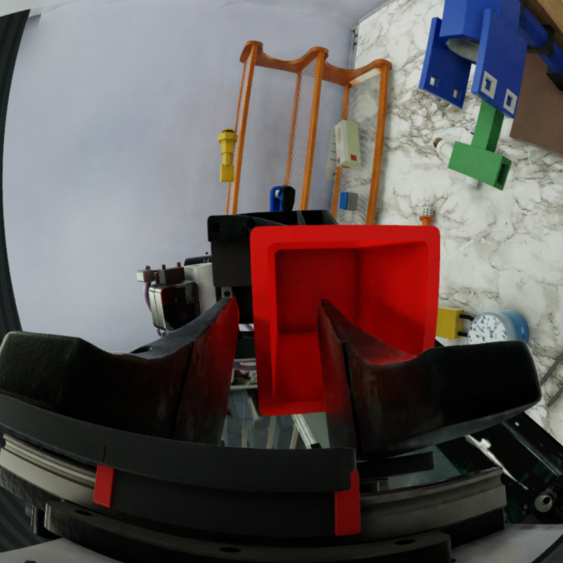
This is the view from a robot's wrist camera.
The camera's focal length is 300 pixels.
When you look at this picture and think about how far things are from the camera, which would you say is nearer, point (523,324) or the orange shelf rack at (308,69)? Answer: point (523,324)
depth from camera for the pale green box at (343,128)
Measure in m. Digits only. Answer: 0.604
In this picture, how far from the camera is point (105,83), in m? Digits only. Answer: 0.525
